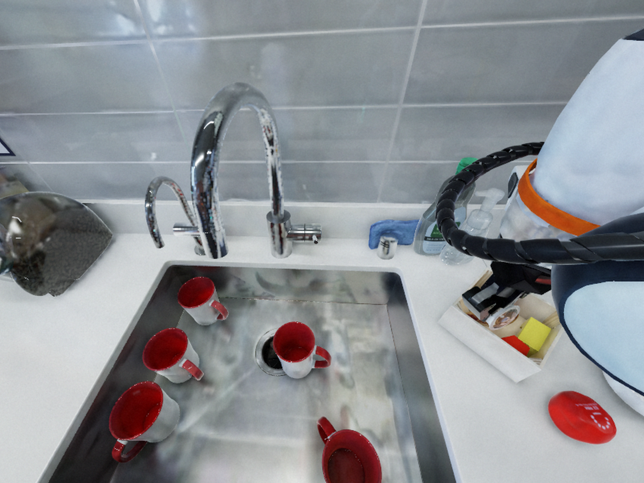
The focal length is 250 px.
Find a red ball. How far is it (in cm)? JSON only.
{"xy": [584, 413], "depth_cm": 32.3}
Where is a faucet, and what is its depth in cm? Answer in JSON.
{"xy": [223, 104], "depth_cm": 26.1}
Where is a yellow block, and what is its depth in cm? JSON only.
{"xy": [535, 329], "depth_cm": 42.0}
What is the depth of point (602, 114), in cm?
14.9
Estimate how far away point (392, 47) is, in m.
0.372
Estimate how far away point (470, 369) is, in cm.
41.1
